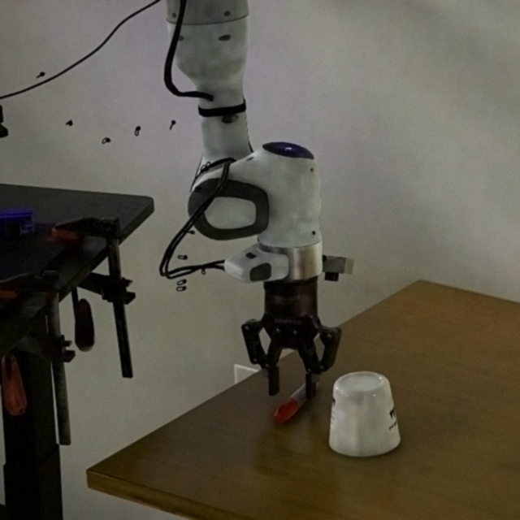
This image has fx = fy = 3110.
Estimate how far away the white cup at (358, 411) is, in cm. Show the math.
Real span ≈ 11.7 cm
Edge pixels: (351, 373), (367, 456)
Apparent span = √((367 - 351)² + (456 - 373)²) = 85 px
Depth = focal length × real span / apparent span = 3110 × 11.7 / 85 = 428.1 cm
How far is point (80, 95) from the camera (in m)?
5.012
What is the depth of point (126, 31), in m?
4.903
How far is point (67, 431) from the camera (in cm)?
426.3
